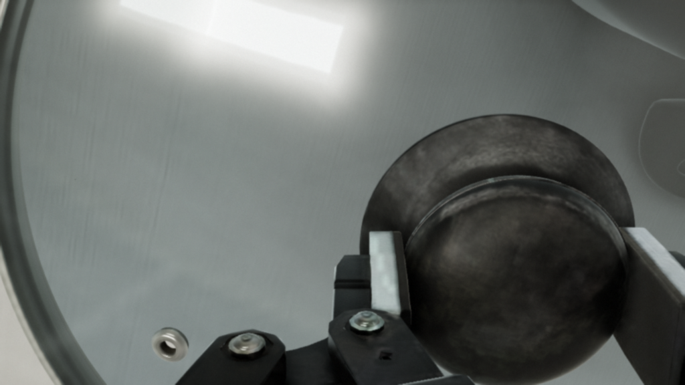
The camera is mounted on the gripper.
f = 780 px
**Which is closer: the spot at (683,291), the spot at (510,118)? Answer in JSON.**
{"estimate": "spot at (683,291)"}

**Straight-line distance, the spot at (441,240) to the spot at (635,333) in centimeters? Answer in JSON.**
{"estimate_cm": 4.1}

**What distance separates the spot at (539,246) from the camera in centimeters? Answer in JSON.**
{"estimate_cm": 14.3}

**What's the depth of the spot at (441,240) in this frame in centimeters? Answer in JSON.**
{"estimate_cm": 14.6}

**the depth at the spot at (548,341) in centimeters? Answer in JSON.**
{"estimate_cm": 14.9}

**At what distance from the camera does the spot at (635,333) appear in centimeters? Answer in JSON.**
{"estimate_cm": 14.8}

